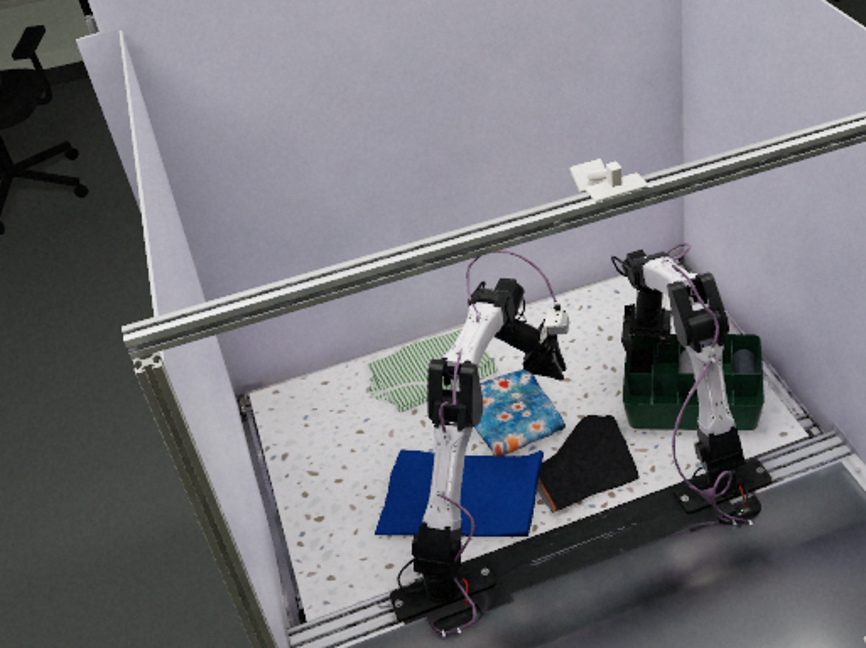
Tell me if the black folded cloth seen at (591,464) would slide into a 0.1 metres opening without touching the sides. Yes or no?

No

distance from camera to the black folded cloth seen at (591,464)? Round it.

2.4 metres

